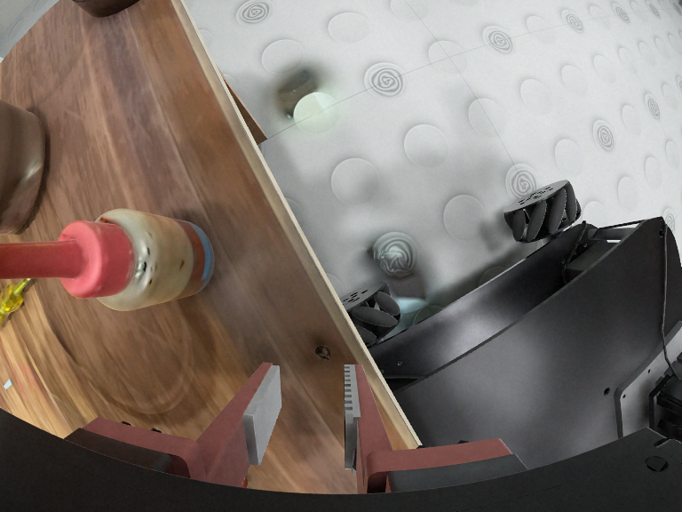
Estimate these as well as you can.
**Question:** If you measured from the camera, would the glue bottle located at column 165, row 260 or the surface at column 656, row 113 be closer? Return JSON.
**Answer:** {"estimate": "glue bottle located at column 165, row 260"}

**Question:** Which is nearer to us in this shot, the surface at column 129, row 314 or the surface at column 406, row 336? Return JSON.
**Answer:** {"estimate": "surface at column 129, row 314"}

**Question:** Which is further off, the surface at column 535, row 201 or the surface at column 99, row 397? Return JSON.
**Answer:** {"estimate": "surface at column 535, row 201"}

